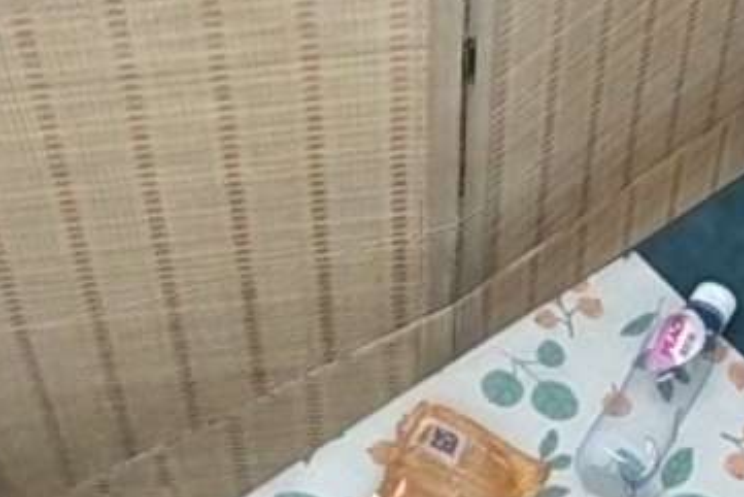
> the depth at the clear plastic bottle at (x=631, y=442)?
111.9 cm
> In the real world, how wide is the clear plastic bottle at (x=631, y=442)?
5.0 cm
